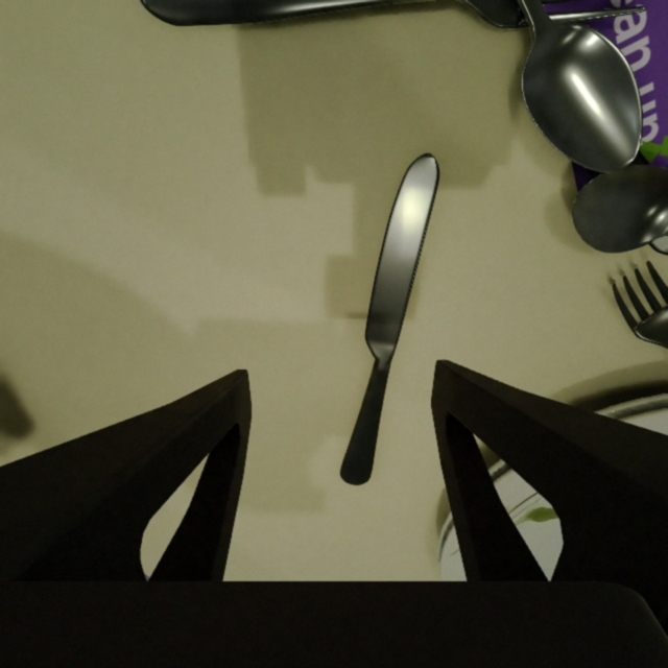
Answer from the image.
d(the steel fork @ (649, 333), pixel (169, 276)): 10.1 in
lens-to-steel spoon @ (603, 93) distance: 6.9 in
the steel fork @ (649, 333) z distance from camera: 9.5 in
point-to-point distance the steel spoon @ (603, 93)–the steel knife @ (382, 329): 5.4 in
depth to the steel knife @ (382, 329): 9.5 in
pixel (602, 284)-pixel (468, 167) closer to camera: Pixel (468, 167)
